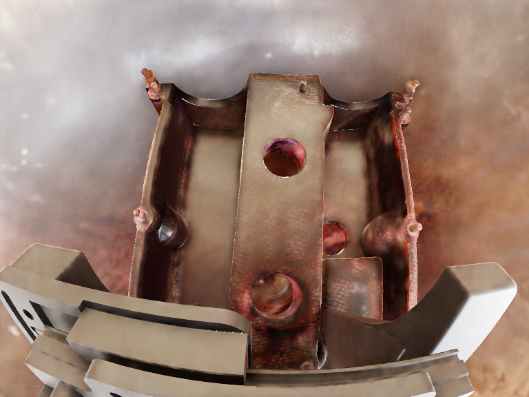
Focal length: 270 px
**Question:** Which direction along each gripper axis, and how far, to get the fingertips on the spot at pixel [234, 256], in centimeters? Format: JSON Count left and up and forward as positive.
**Answer:** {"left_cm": 1.7, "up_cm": 3.0, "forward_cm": 1.8}

**Question:** Is the fingertip distance to the spot at pixel [205, 221] shorter than 4 centimeters? Format: JSON
**Answer:** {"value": false}

**Question:** Align with the spot at pixel [472, 29]: left or right? Format: JSON
**Answer:** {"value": "right"}

**Question:** How far forward along the gripper's pointing direction does the spot at pixel [472, 29] sit relative to the gripper's fingertips, in centimeters? Format: JSON
**Answer:** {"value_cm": 8.8}

**Question:** Which way in the onboard image, up or down, gets the tool pointing at the spot at pixel [472, 29]? Format: JSON
**Answer:** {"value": "up"}

